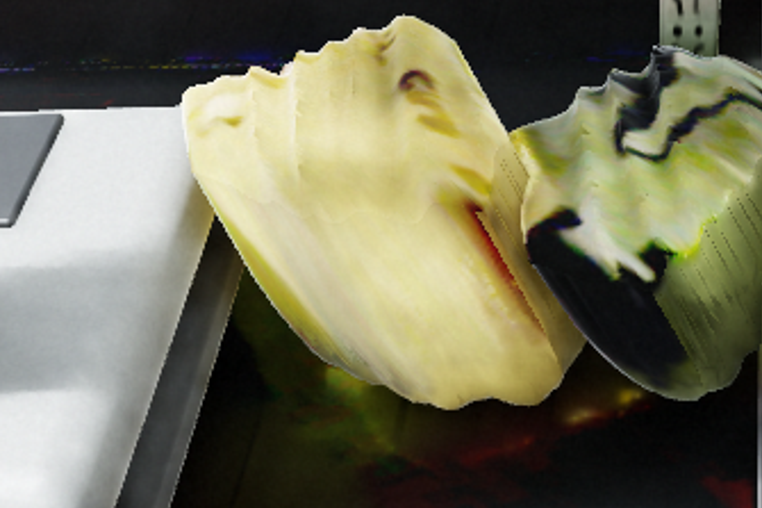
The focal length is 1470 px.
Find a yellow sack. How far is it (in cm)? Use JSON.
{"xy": [342, 222], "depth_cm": 108.6}
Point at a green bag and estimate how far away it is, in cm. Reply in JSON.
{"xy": [651, 228], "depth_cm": 107.7}
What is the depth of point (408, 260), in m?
1.103
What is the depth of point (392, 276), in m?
1.113
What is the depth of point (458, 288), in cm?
111.5
